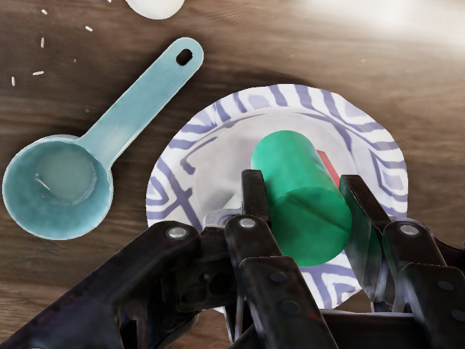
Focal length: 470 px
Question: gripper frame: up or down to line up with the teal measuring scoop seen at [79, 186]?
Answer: down

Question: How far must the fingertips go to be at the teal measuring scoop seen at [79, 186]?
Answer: 17.5cm

